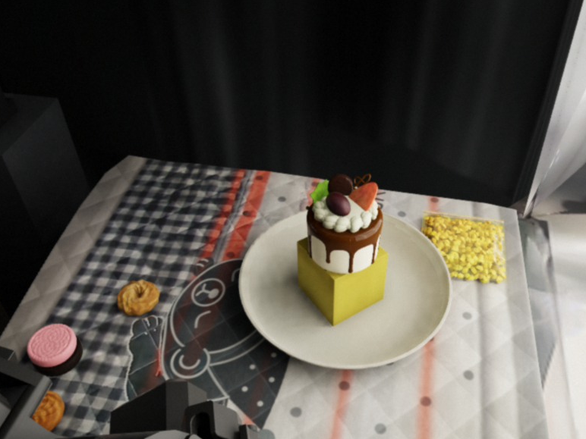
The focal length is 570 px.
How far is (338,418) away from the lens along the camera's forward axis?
0.457 m

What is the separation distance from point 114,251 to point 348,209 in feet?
0.901

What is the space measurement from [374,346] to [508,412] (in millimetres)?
118

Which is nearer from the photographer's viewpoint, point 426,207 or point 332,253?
point 332,253

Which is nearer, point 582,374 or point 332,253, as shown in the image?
point 332,253

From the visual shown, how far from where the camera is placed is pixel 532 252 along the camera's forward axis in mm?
620

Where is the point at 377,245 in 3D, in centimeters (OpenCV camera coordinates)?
(7.2, 2.2, 48.3)

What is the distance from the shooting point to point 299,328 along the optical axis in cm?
51.4

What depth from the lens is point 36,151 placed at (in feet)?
2.618

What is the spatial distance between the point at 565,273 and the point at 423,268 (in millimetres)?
167

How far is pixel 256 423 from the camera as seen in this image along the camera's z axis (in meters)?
0.456

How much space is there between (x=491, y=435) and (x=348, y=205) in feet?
0.691

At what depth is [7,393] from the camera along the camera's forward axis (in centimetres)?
21.5

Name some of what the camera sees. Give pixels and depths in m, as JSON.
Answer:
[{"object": "yellow cube", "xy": [326, 296], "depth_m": 0.503}, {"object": "ring-shaped cookie", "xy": [132, 295], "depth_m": 0.545}, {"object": "chocolate drip cake", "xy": [340, 219], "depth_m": 0.453}, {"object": "dark chocolate cookie", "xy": [70, 362], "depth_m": 0.491}, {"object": "pink round disc", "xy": [52, 338], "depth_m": 0.495}, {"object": "white plate", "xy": [275, 318], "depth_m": 0.520}]

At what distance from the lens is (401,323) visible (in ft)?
1.688

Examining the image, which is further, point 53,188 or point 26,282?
point 26,282

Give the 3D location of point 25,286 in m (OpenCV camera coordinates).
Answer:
(-0.432, 0.108, 0.929)

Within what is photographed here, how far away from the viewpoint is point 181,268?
1.898 ft
